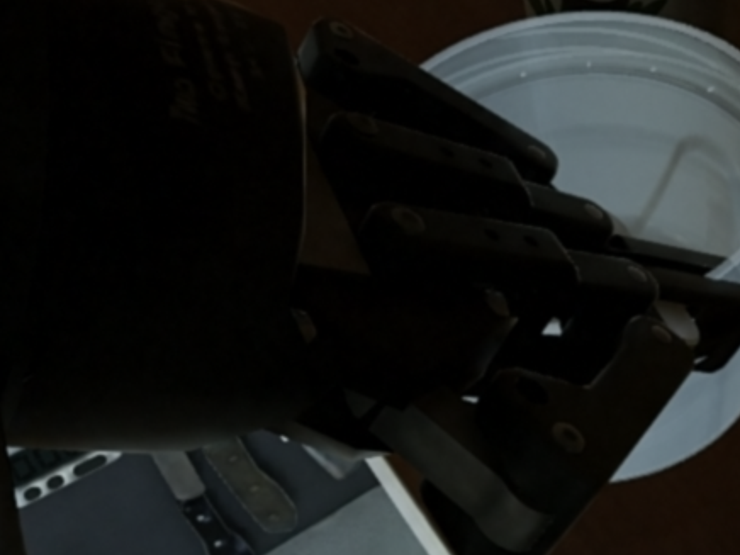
> Looking at this photo, is pixel [285, 67] or pixel [484, 140] farther from where the picture was taken?
A) pixel [484, 140]
B) pixel [285, 67]
A)
> Looking at this photo, is pixel [688, 328] or the kitchen knife at [187, 484] farther from where the picture was taken?
A) the kitchen knife at [187, 484]
B) pixel [688, 328]
A)
> Looking at this photo, is pixel [107, 196] or pixel [68, 543] farther from where the picture was taken?
A) pixel [107, 196]
B) pixel [68, 543]
B)
> Looking at this photo, is pixel [82, 375] or pixel [131, 457] farther from where the picture was taken?
A) pixel [82, 375]
B) pixel [131, 457]
B)
